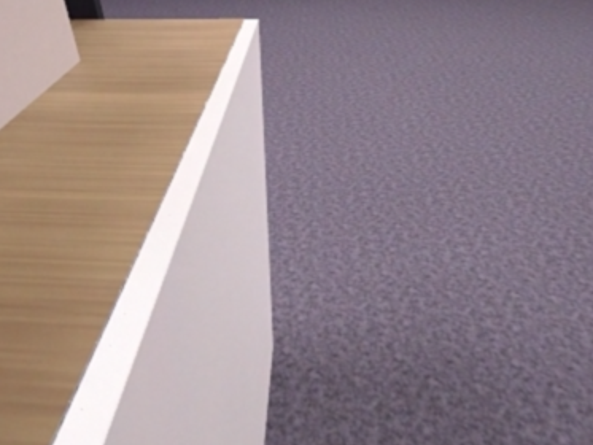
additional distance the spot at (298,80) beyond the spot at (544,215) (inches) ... 20.2
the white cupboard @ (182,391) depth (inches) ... 7.2
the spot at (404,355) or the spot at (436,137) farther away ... spot at (436,137)
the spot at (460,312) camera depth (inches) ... 29.8
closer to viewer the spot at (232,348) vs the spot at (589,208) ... spot at (232,348)
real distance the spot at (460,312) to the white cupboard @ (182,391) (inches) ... 25.6
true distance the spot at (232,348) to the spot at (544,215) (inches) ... 32.6
